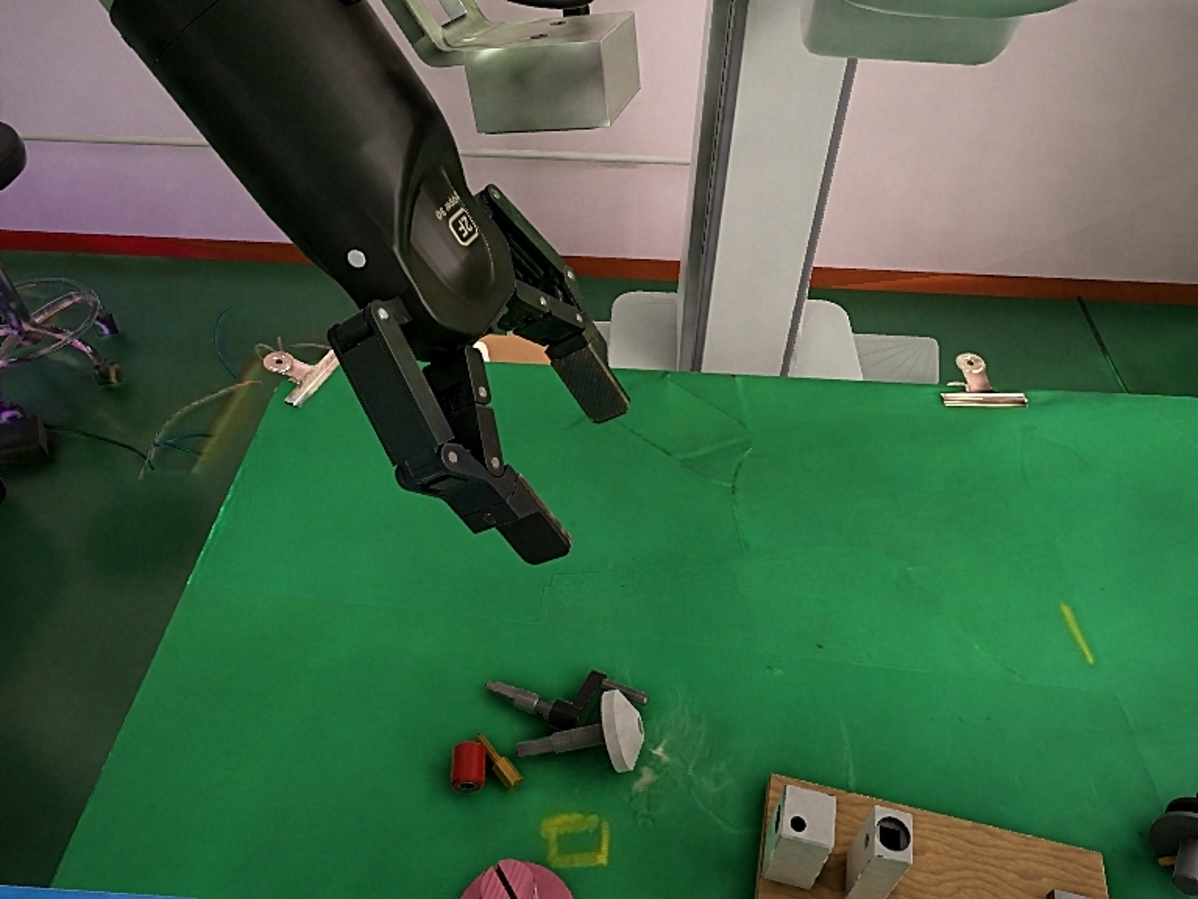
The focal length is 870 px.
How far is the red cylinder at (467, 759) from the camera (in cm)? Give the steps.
Physical size ≈ 3.0 cm
Edges: (467, 741), (467, 792)
Size in pixels = 792 − 741 = 51 px
Depth = focal length × physical size / size in pixels = 870 × 3.0 / 51 = 51.2 cm
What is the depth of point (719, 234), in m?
1.377
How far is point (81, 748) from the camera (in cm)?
141.8
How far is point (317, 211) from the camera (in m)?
0.286
